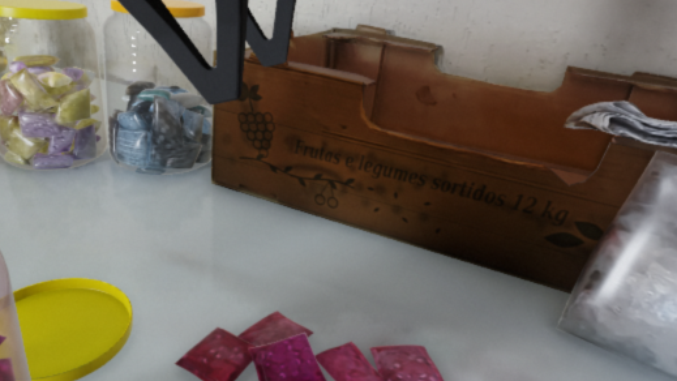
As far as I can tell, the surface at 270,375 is 0.337 m from the camera.
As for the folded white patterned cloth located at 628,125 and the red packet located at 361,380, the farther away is the folded white patterned cloth.
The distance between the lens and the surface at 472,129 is 0.868 m.
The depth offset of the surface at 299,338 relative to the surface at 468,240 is -0.160 m.
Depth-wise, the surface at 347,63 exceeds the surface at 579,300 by 0.467 m.
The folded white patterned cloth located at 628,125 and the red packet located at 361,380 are 0.303 m apart.
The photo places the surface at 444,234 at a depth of 0.531 m.
